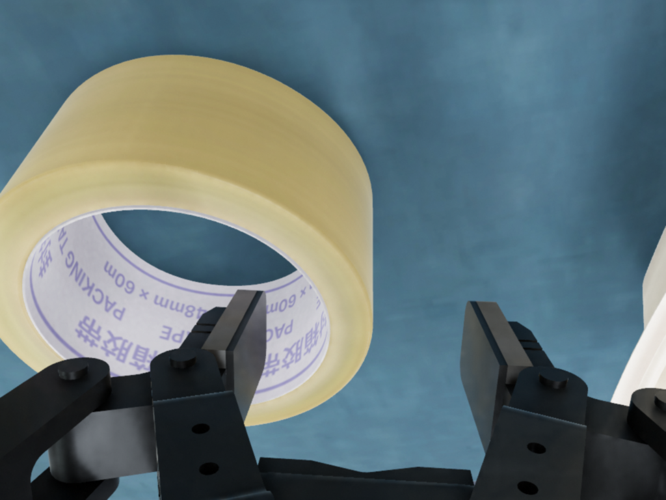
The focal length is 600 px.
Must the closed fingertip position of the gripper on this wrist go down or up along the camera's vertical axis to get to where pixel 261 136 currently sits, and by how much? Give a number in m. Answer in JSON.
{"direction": "up", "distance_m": 0.048}

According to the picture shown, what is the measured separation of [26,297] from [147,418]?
0.207 ft

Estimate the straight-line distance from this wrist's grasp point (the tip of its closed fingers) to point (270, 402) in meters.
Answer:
0.041

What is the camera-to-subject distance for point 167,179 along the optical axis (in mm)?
122

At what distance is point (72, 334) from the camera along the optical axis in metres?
0.171

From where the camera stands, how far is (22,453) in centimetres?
8.8

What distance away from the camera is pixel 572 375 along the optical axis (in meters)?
0.112

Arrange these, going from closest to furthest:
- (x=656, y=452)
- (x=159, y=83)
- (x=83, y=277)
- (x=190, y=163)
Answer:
(x=656, y=452) < (x=190, y=163) < (x=159, y=83) < (x=83, y=277)

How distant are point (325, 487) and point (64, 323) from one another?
11.5 centimetres

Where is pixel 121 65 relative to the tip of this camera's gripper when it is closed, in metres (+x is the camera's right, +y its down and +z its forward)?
(-0.063, -0.070, 0.002)

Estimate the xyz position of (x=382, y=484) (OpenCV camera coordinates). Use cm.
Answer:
(0.7, 3.2, 8.3)

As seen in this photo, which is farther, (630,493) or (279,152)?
(279,152)

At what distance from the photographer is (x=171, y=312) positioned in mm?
201

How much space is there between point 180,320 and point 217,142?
8.9cm

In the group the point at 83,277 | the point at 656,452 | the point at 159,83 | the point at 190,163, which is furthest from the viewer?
the point at 83,277

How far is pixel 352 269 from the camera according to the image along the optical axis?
0.137 metres

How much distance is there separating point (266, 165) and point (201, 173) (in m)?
0.016

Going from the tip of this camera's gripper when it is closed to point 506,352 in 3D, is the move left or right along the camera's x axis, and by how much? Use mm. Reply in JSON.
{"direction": "right", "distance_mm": 28}

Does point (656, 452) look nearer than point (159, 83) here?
Yes

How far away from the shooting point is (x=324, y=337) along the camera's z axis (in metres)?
0.161

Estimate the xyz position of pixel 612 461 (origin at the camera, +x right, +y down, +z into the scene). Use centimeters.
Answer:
(4.8, 3.6, 10.3)

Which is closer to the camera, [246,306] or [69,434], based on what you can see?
[69,434]

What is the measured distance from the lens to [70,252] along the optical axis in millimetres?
175

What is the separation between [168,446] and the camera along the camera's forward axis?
80mm

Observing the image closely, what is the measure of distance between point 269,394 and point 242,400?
4.5cm

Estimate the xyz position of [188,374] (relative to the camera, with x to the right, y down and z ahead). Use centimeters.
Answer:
(-2.6, 2.2, 10.8)

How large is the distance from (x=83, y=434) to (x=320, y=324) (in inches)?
3.06
